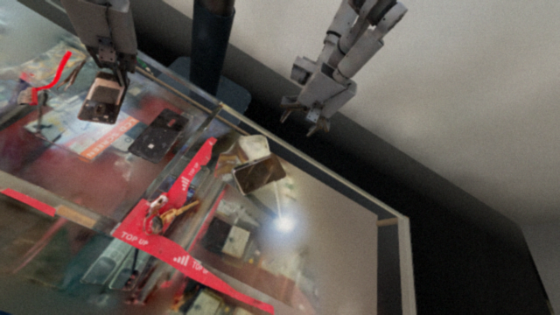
From the lens, the dark rectangular slab at 250,175 is about 58.1 cm away.
From the viewpoint of this photo, the surface at 172,65 is 122.7 cm away.
Seen from the camera, the opened smartphone at 107,101 lies at a depth of 49.9 cm.
The vector from the black phone back cover at 155,139 to the dark rectangular slab at 250,175 has a length of 26.9 cm.
Comparing the surface at 247,9 with the black phone back cover at 155,139, the nearer to the camera is the black phone back cover at 155,139.
The red brush at 31,99 appears at a camera distance of 43.3 cm.
